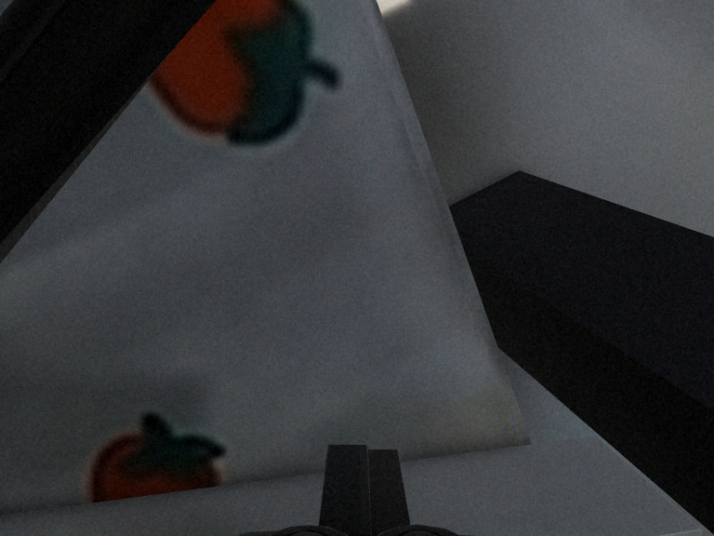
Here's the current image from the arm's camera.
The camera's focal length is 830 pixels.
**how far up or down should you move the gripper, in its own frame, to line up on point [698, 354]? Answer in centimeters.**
Move 4.7 cm down.

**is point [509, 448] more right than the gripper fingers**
Yes

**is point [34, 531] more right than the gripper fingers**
No

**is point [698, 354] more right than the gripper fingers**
Yes

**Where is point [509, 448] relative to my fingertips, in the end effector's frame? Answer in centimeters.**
Move the gripper 3.8 cm right, 1.3 cm down and 7.1 cm forward.

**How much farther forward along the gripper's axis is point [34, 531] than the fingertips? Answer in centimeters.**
Close to 3.7 cm.

